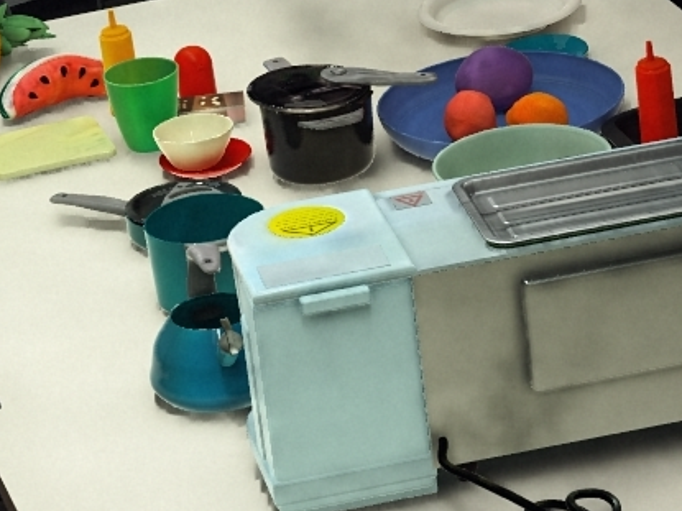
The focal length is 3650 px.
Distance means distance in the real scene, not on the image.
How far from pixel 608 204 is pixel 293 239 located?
0.259 m

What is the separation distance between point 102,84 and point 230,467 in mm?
900

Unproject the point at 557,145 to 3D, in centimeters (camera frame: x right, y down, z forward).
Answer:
(20.5, -10.4, 344.5)

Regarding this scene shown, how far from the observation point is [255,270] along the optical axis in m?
2.917

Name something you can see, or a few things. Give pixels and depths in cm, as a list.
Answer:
- light blue toaster oven [444,339]: 292.1 cm
- grey tray [516,212]: 298.5 cm
- green cup [137,109]: 370.0 cm

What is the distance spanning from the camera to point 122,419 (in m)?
3.175

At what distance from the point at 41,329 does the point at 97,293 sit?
84 millimetres

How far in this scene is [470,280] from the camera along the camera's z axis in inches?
114.40

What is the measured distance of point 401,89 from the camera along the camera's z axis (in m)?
3.736

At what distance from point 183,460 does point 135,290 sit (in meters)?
0.368

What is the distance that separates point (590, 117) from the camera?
3.675 meters

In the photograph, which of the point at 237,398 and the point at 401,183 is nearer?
the point at 237,398

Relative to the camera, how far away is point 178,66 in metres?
3.723

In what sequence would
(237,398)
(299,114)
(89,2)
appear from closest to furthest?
(237,398) < (299,114) < (89,2)

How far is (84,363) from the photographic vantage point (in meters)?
3.288

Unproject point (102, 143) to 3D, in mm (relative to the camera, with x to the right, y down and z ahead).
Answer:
(-245, -115, 3747)

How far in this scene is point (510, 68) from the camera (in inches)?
145.22

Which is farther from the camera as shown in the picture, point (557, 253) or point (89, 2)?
point (89, 2)
